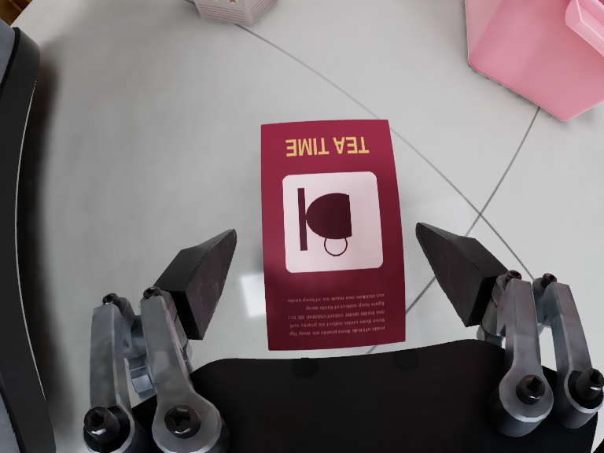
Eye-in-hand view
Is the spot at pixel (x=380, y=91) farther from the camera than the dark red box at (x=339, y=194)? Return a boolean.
True
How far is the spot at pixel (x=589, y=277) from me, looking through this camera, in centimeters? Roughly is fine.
18 cm.
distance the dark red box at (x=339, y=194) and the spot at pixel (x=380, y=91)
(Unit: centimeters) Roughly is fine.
14 cm.
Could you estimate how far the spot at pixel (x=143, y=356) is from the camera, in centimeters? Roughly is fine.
7 cm.
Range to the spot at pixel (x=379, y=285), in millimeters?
115 mm.
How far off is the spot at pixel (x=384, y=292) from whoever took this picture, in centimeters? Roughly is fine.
11 cm.
